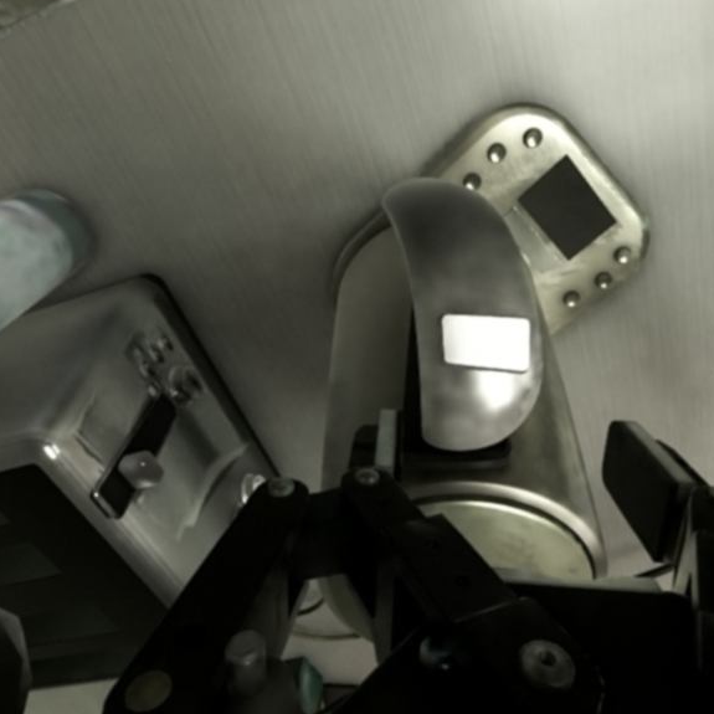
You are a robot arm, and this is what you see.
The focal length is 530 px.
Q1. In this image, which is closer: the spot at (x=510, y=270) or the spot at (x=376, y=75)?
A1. the spot at (x=510, y=270)

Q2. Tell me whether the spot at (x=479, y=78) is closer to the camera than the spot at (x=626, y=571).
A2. yes

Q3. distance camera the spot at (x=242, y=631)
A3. 8.2 centimetres

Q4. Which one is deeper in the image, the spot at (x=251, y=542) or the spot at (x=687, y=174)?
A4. the spot at (x=687, y=174)

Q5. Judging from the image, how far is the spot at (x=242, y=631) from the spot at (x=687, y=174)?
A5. 39.7 centimetres

